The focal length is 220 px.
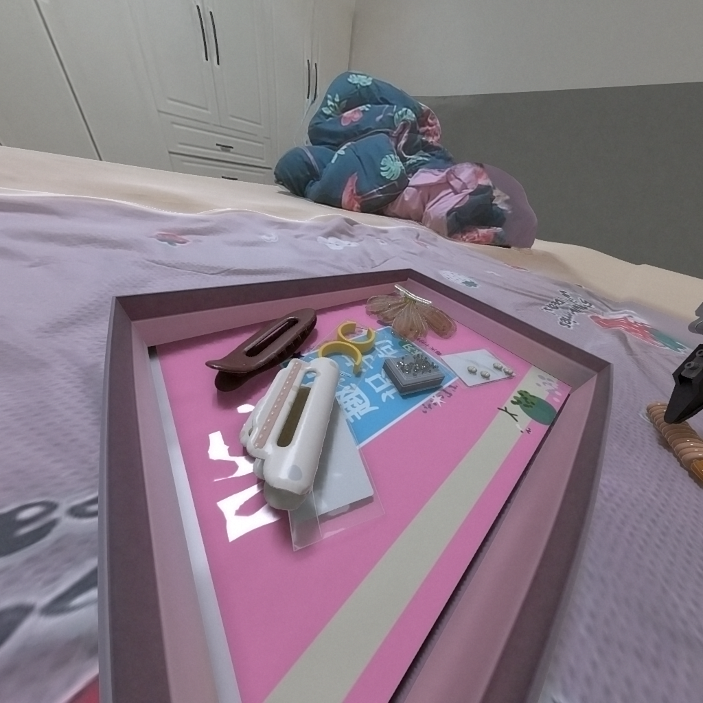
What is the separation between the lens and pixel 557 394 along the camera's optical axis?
0.207 metres

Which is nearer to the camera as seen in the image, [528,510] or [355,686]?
[355,686]

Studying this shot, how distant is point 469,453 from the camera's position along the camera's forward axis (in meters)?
0.146

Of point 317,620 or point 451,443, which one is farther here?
point 451,443

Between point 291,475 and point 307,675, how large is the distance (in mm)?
60

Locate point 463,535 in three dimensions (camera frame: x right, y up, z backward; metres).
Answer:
(0.055, -0.090, -0.110)

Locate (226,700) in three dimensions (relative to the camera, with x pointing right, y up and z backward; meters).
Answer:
(-0.038, -0.106, -0.068)

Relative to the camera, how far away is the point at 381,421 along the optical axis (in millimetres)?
154

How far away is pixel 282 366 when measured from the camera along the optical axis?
0.179 meters

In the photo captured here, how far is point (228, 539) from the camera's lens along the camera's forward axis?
0.095 meters

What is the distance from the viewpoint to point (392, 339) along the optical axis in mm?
234

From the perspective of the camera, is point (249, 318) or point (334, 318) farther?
point (334, 318)

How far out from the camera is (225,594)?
8.4 cm

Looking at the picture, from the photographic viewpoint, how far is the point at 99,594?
5.3 cm

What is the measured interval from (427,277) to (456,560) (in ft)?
0.955

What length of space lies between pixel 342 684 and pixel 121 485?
98mm
